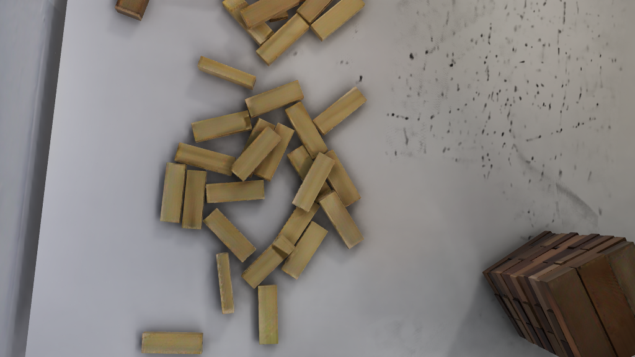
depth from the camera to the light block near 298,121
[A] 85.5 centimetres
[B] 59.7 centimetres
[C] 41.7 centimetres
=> B
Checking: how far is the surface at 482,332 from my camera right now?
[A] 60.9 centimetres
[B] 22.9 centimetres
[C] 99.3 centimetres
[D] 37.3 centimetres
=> A
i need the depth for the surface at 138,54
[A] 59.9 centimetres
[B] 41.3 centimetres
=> A
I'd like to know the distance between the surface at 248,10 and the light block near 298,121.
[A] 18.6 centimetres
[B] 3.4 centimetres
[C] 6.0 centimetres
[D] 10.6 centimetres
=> D
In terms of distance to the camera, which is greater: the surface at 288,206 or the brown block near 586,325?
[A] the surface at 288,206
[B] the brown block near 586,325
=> A
